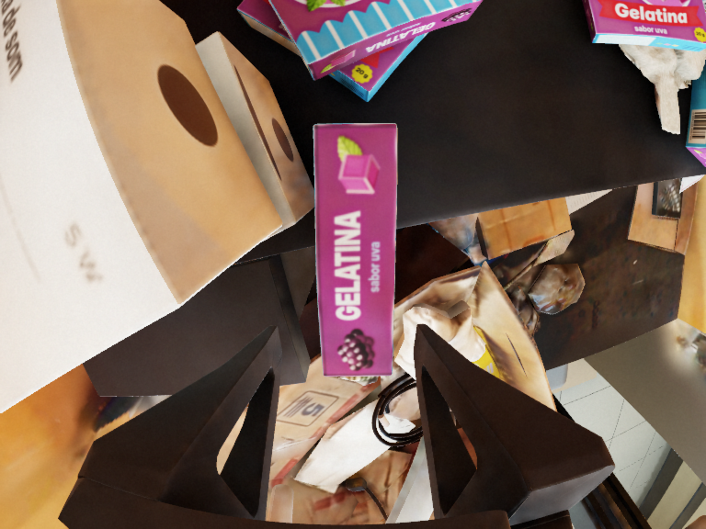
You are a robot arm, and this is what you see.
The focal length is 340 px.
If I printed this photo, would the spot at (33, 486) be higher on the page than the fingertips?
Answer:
no
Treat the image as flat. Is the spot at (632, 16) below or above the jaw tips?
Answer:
above
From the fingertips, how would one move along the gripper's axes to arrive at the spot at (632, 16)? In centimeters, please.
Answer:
right: 17.7 cm, then up: 15.5 cm, then forward: 8.8 cm
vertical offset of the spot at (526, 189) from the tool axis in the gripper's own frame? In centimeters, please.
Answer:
up: 2.7 cm
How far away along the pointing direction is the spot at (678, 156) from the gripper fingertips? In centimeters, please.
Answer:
10.5 cm
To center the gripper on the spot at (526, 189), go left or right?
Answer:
right
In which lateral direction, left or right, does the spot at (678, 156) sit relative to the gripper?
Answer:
right
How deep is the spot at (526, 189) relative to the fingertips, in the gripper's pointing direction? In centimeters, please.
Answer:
9.6 cm
